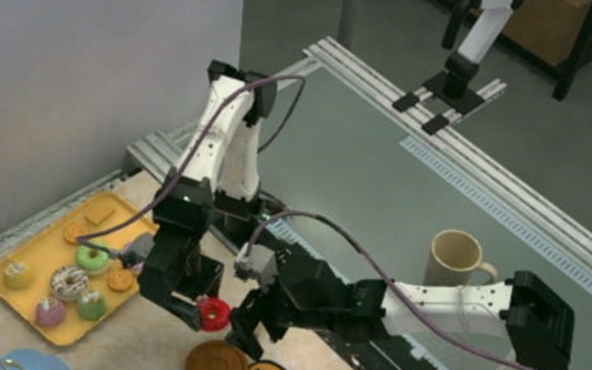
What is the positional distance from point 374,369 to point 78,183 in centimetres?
71.9

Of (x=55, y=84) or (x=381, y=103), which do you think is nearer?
(x=55, y=84)

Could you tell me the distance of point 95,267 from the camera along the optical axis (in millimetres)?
1640

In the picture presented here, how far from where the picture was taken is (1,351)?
1540 mm

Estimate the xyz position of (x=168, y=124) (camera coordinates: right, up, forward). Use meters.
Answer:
(-0.275, 0.130, 1.937)

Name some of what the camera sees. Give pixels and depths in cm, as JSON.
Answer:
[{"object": "yellow cake", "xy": [16, 279], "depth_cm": 160.3}]

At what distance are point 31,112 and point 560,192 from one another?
191.6cm

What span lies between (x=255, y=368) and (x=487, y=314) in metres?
0.525

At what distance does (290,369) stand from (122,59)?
2.163 feet

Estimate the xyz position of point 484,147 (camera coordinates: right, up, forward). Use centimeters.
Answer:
(64.7, 12.9, 307.0)

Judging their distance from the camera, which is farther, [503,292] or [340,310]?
[340,310]

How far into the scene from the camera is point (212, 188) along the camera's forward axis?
4.367ft

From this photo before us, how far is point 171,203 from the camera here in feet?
4.235

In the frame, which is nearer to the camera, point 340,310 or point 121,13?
point 340,310

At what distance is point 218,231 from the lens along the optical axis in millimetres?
1757

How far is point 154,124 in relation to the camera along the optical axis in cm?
190.1

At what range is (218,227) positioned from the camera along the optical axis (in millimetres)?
1750

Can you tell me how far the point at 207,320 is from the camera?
4.809 feet
